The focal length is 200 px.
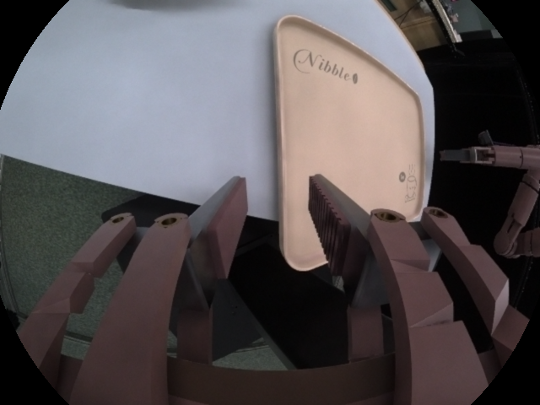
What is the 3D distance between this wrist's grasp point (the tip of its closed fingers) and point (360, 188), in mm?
164

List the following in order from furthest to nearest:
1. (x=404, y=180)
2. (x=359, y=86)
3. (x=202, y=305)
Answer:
1. (x=404, y=180)
2. (x=359, y=86)
3. (x=202, y=305)

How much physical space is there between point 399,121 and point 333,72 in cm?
17.5

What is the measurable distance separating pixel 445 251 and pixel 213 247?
0.196 ft

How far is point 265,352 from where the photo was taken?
3.470 ft

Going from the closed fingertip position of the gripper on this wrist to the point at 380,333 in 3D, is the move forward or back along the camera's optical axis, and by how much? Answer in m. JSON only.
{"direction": "back", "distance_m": 0.069}

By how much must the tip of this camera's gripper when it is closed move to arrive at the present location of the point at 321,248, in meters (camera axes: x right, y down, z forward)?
(0.052, 0.055, 0.101)

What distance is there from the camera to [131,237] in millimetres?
44

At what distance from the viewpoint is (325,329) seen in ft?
0.723

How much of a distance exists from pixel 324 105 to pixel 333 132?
0.031m

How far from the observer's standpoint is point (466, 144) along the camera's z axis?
0.734 m

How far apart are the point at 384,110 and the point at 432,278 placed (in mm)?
304

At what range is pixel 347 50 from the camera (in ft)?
0.609

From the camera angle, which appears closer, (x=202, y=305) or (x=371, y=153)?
(x=202, y=305)

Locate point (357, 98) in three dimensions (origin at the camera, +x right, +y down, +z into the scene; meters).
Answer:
(0.109, -0.130, 0.205)

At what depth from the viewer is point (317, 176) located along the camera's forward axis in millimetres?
98

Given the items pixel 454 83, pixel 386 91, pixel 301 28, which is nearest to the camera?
pixel 301 28

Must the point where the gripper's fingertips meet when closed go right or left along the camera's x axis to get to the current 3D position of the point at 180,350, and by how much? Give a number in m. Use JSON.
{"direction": "left", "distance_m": 0.026}

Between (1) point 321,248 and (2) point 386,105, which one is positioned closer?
(1) point 321,248

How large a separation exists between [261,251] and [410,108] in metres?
0.463

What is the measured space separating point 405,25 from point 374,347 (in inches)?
72.81

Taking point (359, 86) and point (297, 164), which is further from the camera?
point (359, 86)

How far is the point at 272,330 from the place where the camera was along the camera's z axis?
0.243m

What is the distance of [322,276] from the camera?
0.655 meters

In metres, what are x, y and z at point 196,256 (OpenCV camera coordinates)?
(-0.018, 0.013, 0.044)

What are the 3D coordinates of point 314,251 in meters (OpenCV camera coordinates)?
(0.048, 0.053, 0.203)

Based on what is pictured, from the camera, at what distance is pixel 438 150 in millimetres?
914
